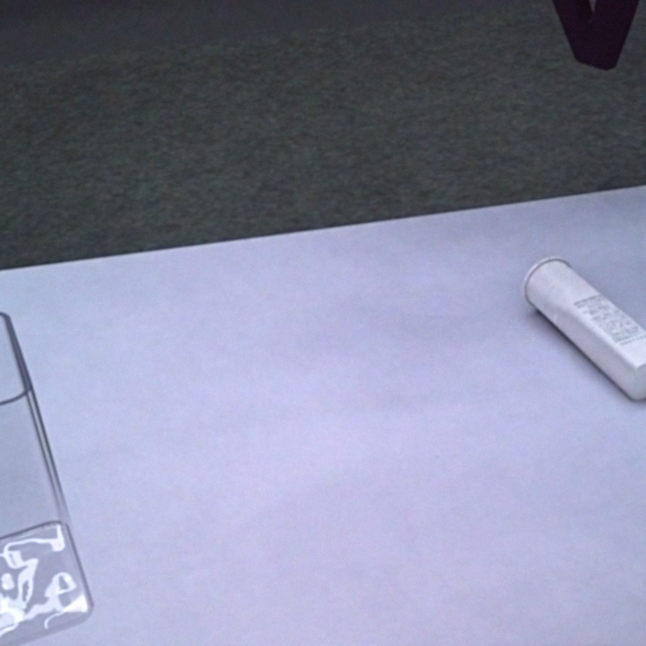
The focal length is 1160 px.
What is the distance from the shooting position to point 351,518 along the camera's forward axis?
45.0cm

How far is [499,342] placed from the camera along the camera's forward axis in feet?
1.78

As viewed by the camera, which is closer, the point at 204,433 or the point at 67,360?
the point at 204,433

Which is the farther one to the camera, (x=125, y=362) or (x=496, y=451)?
(x=125, y=362)

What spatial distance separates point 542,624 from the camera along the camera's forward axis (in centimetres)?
39.4

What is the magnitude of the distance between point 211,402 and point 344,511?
0.330 ft

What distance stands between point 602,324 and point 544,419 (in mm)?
53

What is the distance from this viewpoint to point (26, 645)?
41.0 cm

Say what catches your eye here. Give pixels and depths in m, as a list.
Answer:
- white glue stick [584, 313]: 0.517 m

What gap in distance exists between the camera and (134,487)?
47.9 cm

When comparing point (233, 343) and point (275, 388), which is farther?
point (233, 343)

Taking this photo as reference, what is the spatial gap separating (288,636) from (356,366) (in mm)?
165

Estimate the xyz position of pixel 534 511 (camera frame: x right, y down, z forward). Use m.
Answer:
(0.081, 0.072, 0.442)

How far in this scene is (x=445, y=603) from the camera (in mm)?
407

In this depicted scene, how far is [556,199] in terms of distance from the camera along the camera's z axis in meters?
0.66

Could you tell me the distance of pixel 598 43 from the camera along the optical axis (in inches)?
13.45

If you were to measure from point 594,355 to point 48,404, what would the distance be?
9.82 inches

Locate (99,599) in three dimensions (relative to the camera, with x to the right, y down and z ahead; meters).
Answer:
(-0.082, 0.101, 0.426)
